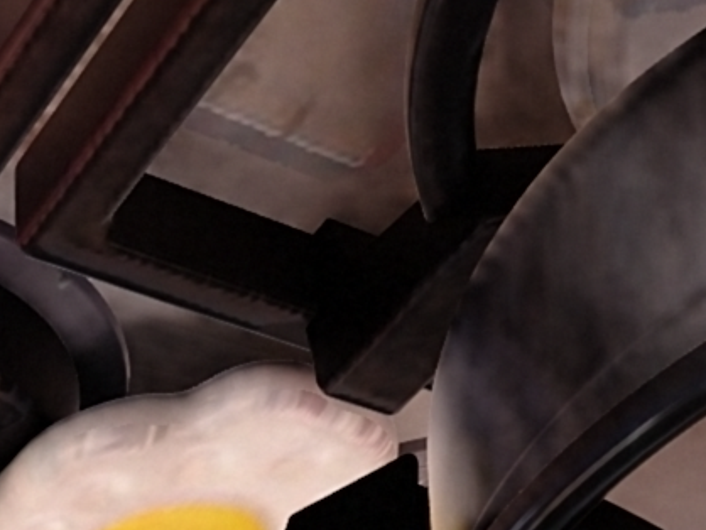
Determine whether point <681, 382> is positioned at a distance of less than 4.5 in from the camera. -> Yes
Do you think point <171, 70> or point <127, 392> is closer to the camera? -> Point <171, 70>
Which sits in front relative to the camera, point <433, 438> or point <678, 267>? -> Point <678, 267>
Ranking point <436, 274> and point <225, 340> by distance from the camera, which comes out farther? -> Point <225, 340>
